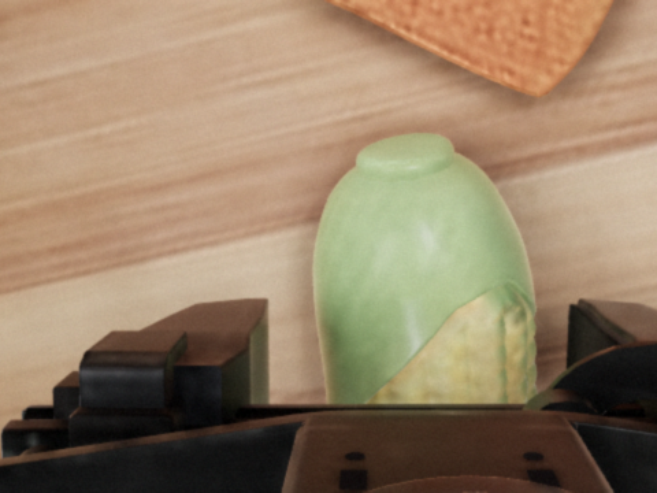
**Give the straight-line distance between the spot at (2, 345) and the tool tip. Round it.**
3 inches

**Is the spot at (58, 267) left or right of the robot hand?**
left

